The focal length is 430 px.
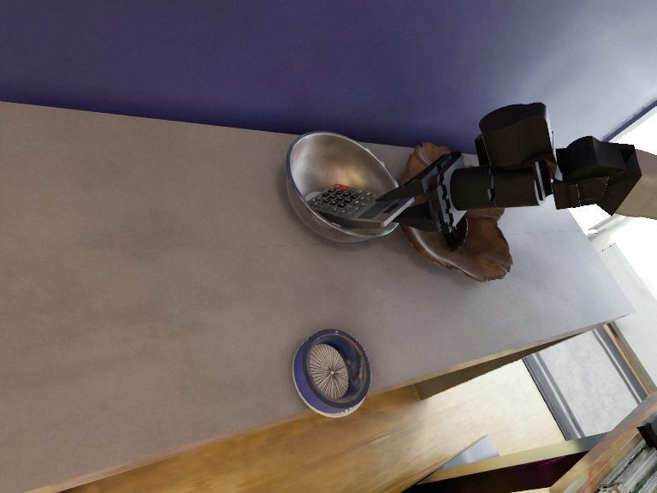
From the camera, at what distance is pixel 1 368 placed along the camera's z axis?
396mm

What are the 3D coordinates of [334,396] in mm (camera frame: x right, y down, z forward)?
(7, 182, 527)

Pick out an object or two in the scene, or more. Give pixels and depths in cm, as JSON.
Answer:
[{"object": "blue tape roll", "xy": [361, 374], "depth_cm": 53.7}]

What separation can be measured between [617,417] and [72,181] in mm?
2323

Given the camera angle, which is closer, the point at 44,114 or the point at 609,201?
the point at 609,201

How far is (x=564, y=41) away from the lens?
0.836m

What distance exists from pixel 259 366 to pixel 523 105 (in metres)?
0.427

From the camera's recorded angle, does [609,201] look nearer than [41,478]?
No

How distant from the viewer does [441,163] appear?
0.591m

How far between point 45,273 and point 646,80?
1.338 meters

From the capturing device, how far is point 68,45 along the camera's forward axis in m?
0.512

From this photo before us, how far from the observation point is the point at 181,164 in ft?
2.011

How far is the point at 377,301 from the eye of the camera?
0.649 meters

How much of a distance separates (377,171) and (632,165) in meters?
0.346

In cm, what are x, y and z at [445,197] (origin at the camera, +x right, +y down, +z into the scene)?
(15.0, -6.3, 56.0)

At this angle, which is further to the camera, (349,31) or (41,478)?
(349,31)

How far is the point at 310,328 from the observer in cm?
57.1

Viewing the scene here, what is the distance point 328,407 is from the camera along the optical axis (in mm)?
495
